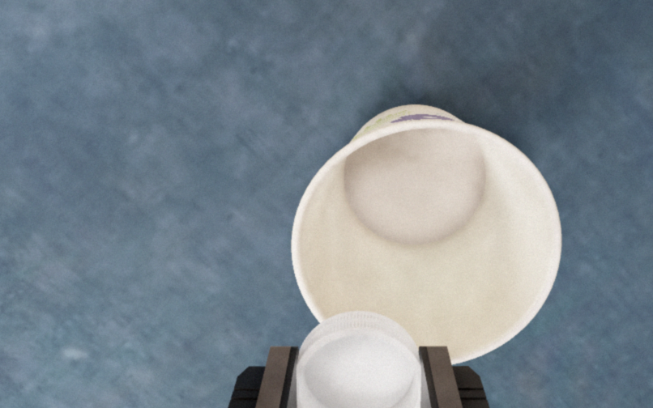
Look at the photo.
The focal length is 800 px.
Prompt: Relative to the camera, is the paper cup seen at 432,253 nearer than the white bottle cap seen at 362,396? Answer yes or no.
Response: no

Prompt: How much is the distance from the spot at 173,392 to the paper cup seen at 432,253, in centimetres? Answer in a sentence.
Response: The actual distance between the spot at 173,392 and the paper cup seen at 432,253 is close to 12.5 cm.

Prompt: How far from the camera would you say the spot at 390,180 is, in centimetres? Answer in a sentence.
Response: In camera coordinates, the spot at 390,180 has a depth of 29.8 cm.

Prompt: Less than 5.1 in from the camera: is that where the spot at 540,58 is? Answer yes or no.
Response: no

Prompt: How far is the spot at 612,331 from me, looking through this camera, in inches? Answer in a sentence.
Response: From the lens, the spot at 612,331 is about 12.4 in away.

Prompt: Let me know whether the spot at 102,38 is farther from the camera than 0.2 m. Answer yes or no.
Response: yes

